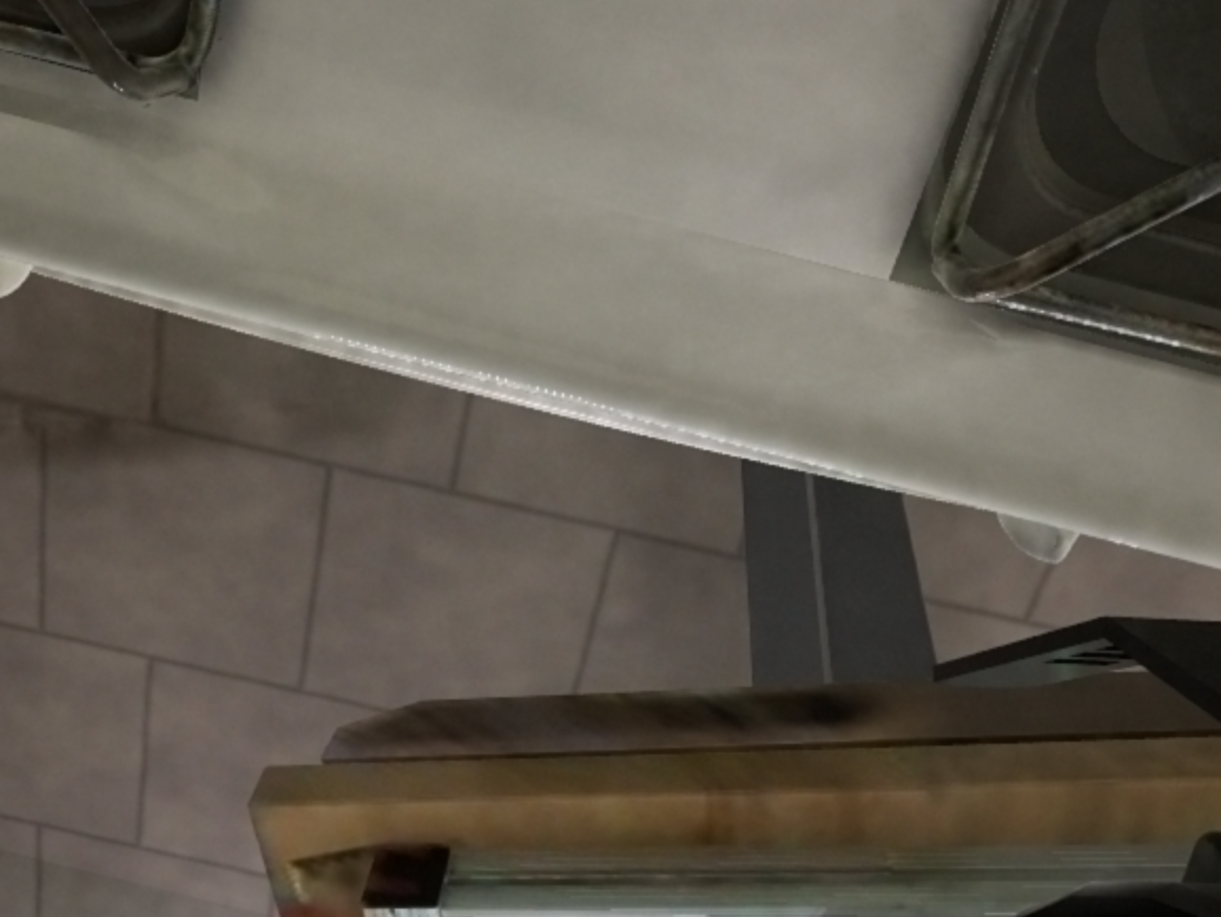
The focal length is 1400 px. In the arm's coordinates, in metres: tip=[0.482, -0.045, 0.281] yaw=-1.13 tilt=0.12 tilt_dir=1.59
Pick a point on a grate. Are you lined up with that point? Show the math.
Grate: pixel (163, 77)
Going straight down, the gripper lands at: (647, 10)
Gap right in the picture ~ -0.111 m
Gap up in the picture ~ -0.013 m
Picture right, in the arm's axes = (cos(yaw), sin(yaw)) = (cos(-1.13), sin(-1.13)) = (0.427, -0.904)
Picture up, in the arm's axes = (-sin(yaw), cos(yaw)) = (0.904, 0.427)
Move = gap right * picture right + gap up * picture up = -0.111 * (0.427, -0.904) + (-0.013) * (0.904, 0.427) = (-0.059, 0.095) m
Target = tip + move = (0.482, -0.045) + (-0.059, 0.095) = (0.423, 0.050) m
Length of the move = sqrt((-0.059)**2 + 0.095**2) = 0.112 m
Lined up (within 0.02 m)? 0.112 >= 0.02, so no
